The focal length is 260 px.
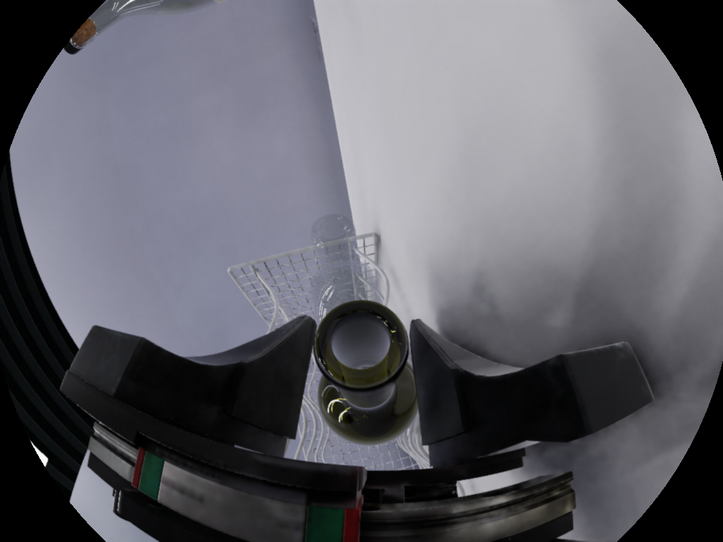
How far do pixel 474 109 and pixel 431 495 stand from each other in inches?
5.47

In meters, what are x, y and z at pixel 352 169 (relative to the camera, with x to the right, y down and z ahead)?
(-0.011, -0.126, 0.303)

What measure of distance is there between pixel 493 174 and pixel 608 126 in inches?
1.63

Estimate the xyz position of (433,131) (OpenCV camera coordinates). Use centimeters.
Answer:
(3.0, -5.8, 9.3)

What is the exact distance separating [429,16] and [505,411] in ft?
0.407

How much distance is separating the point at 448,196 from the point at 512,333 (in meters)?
0.059

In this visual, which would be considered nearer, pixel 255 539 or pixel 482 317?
pixel 255 539

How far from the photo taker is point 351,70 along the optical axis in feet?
0.594

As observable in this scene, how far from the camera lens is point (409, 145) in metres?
0.121

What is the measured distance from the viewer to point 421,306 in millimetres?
168

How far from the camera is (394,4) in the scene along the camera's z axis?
74mm

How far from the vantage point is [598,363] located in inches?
0.98

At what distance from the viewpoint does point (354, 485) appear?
0.020 m

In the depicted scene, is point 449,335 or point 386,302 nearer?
point 449,335

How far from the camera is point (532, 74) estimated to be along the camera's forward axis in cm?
3.7

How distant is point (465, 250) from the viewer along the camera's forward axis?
0.096m

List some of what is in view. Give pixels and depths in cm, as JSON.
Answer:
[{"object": "green wine bottle", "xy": [360, 340], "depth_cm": 10.3}, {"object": "white wine rack", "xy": [414, 449], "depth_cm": 16.9}]

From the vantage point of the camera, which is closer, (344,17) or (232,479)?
(232,479)
